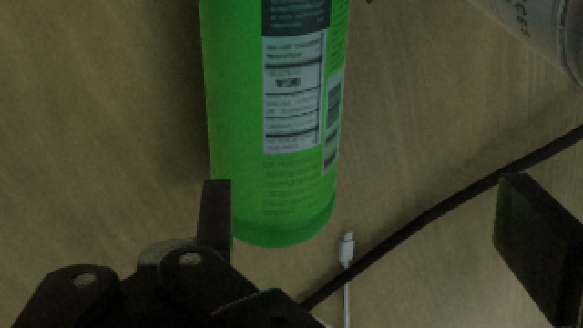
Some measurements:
Determine whether point 181,203 or point 124,321 is closer to the camera.
A: point 124,321 B: point 181,203
A: point 124,321
Estimate the real-world distance between point 516,272 and the black cable seen at 370,259.
A: 28.8 centimeters B: 9.3 centimeters C: 16.3 centimeters
A: 28.8 centimeters
Distance of the black cable seen at 370,259 from the lens?
A: 44.3 centimeters B: 94.6 centimeters
A: 44.3 centimeters
For point 556,97 and point 164,130, how much farther from the camera is the first?
A: 9.0 centimeters B: 4.6 centimeters
A: 9.0 centimeters
Which sits closer to the camera, point 516,272 or point 538,155, in this frame?
A: point 516,272 B: point 538,155
A: point 516,272
